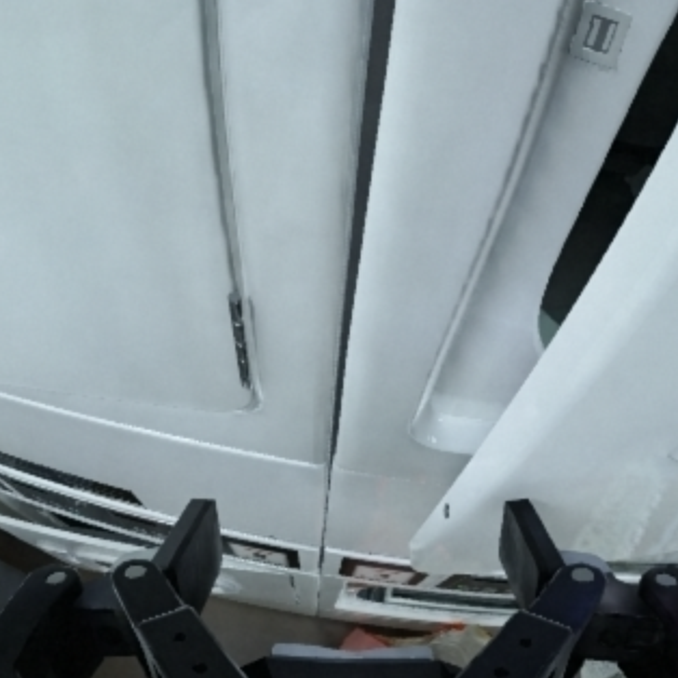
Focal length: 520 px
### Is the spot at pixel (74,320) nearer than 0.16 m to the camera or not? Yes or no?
no

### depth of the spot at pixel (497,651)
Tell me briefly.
Depth: 0.074 m.

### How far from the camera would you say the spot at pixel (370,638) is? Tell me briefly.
Somewhere near 1.306 m.

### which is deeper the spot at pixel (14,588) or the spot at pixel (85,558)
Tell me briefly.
My answer is the spot at pixel (14,588).

